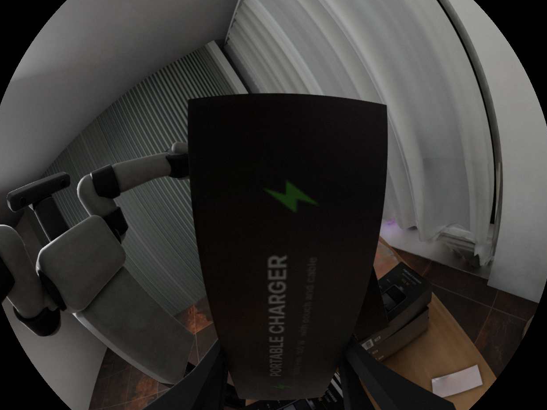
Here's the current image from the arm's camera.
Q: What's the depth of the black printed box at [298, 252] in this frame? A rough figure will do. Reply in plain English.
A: The camera sees the black printed box at [298, 252] at a depth of 6 centimeters.
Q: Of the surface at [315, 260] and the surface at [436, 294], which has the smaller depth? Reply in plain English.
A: From the camera's viewpoint, the closer of the surface at [315, 260] and the surface at [436, 294] is the surface at [315, 260].
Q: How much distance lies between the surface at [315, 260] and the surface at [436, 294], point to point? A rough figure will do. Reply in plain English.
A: Measured in 3D, the distance from the surface at [315, 260] to the surface at [436, 294] is 144 centimeters.
